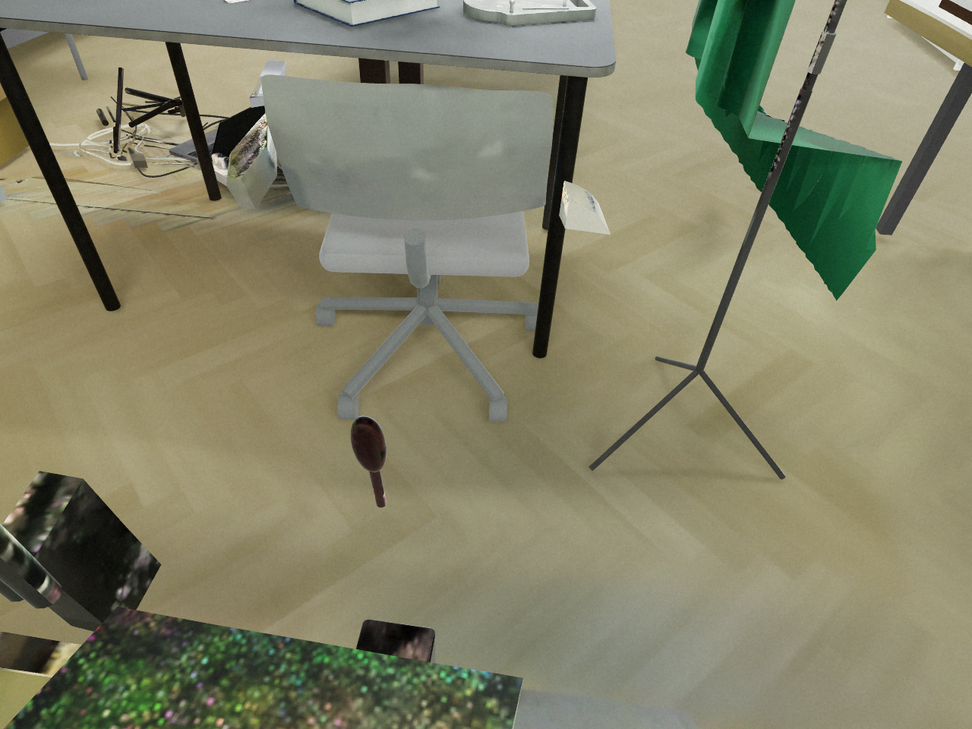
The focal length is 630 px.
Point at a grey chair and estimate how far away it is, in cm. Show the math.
Location: (336, 164)
Endpoints: (273, 143), (549, 160)
Size in the image = sqrt((549 - 273)**2 + (160 - 143)**2) = 277 px
Actual size ~ 44.0 cm
Depth = focal length * actual size / size in the image = 630 * 44.0 / 277 = 100.1 cm
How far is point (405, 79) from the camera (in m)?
2.382
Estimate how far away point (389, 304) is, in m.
1.602
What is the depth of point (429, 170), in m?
0.990
